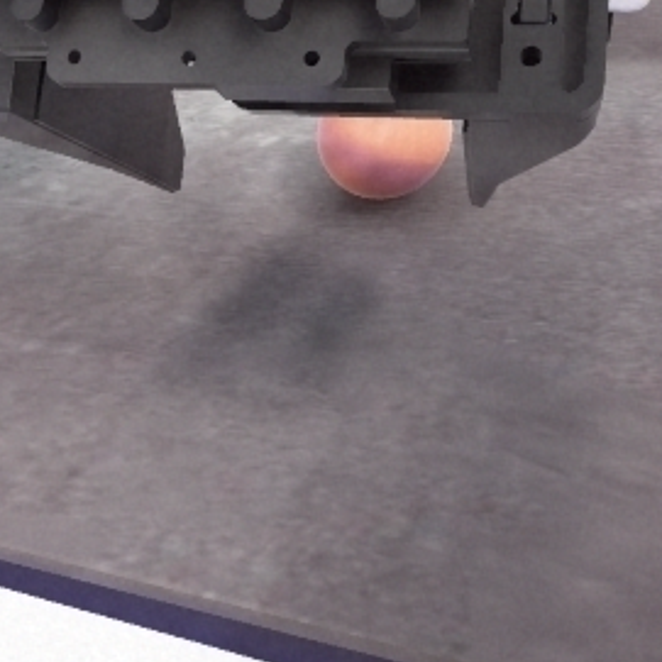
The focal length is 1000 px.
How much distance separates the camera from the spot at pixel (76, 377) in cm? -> 25.3 centimetres.
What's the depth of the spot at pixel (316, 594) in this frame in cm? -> 19.4 centimetres.
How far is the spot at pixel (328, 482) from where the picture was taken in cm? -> 21.9 centimetres.
